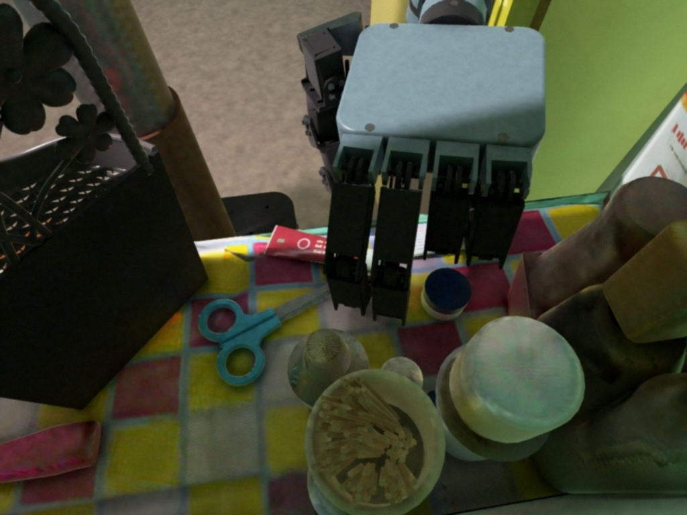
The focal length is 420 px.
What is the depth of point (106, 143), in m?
0.19
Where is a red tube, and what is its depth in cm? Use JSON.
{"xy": [305, 245], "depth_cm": 32.8}
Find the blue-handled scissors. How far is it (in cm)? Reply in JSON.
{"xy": [253, 325], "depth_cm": 29.9}
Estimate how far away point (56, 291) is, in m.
0.21
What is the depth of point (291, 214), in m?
1.33
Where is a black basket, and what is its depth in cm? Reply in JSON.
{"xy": [132, 262], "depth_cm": 24.5}
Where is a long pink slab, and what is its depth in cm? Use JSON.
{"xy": [54, 442], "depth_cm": 25.2}
